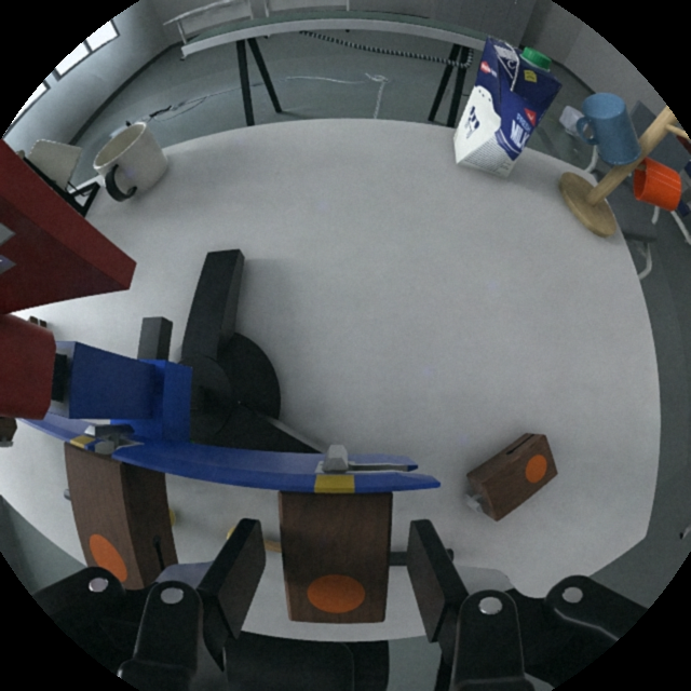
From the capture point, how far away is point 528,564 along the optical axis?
16.9cm

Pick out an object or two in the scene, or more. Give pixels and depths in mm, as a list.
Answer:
- white cup (136,154): 210 mm
- wooden mug tree (573,188): 254 mm
- long green-topped table (464,55): 631 mm
- long bar (125,391): 91 mm

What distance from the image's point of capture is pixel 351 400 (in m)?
0.208

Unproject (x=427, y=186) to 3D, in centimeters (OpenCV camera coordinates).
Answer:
(8.8, -17.1, 25.5)

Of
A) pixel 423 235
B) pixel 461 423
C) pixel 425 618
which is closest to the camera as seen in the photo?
pixel 425 618

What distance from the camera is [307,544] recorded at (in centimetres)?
7.2

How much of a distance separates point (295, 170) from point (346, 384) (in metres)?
0.236

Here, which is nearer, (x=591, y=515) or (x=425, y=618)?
(x=425, y=618)

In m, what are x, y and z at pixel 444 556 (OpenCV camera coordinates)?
(0.025, 0.054, 0.054)

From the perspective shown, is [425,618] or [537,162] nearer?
[425,618]

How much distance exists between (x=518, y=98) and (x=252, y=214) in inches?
11.51

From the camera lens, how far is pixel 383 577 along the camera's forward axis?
0.228 feet

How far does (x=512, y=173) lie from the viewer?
10.50 inches

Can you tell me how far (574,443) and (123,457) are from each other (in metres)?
0.333

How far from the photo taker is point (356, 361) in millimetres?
215

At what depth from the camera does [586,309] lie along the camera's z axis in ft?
0.740

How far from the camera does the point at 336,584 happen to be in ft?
0.226

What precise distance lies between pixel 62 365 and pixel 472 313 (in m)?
0.268
